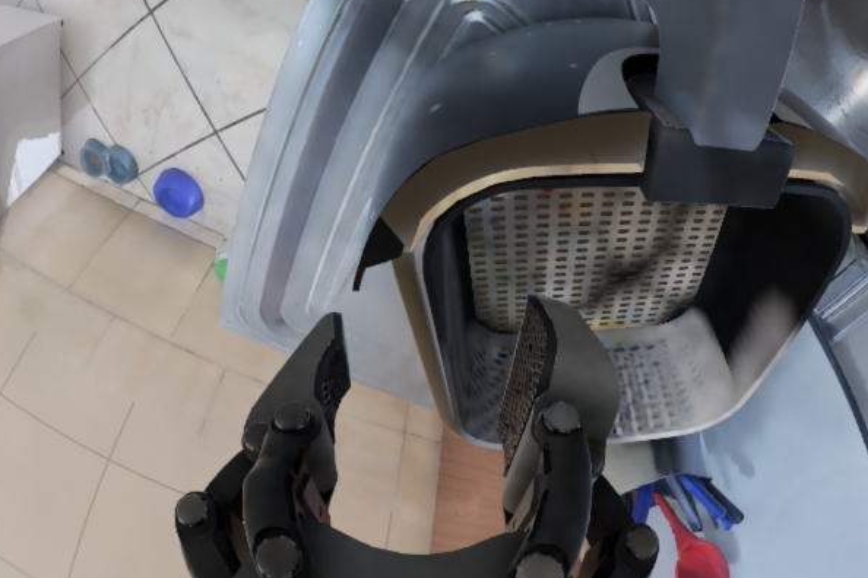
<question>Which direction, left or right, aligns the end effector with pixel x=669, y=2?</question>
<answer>Right.</answer>
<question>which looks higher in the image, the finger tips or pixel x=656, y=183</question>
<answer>Pixel x=656, y=183.</answer>
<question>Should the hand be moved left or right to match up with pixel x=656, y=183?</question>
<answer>Right.</answer>
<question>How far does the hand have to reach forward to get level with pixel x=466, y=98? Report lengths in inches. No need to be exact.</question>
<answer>2 in.</answer>
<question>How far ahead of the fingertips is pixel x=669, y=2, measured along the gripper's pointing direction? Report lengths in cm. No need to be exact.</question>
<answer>3 cm.</answer>
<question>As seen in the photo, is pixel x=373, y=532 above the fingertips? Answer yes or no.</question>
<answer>No.</answer>
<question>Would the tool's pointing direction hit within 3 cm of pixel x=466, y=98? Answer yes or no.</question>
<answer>No.</answer>
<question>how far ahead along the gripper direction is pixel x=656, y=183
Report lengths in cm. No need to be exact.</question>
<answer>1 cm.</answer>
